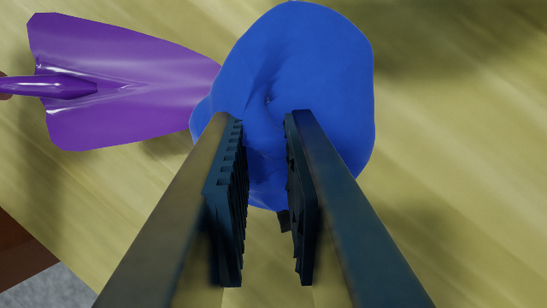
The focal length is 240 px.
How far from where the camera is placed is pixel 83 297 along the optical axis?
1177 millimetres

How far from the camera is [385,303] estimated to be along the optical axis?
0.073ft

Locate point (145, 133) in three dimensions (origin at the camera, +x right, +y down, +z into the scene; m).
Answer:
(-0.071, -0.011, 0.133)

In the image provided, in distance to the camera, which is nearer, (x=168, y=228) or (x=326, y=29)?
(x=168, y=228)

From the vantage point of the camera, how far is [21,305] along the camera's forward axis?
125.3 cm

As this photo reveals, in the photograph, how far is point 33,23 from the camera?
0.113 metres

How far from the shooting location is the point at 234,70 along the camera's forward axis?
0.075m

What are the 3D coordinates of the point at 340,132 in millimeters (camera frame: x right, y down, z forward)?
(21, -7, 74)

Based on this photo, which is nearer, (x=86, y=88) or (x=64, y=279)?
(x=86, y=88)

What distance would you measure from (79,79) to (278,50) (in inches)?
4.64

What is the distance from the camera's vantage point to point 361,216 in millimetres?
32

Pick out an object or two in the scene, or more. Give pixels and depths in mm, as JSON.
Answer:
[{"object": "purple trowel", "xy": [154, 97], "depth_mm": 135}]

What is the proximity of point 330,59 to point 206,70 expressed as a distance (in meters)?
0.078

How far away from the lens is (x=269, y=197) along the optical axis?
3.37 inches

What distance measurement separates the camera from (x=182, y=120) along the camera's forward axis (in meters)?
0.134

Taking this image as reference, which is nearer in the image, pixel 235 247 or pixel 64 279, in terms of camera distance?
pixel 235 247

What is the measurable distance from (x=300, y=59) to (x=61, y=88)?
0.127m
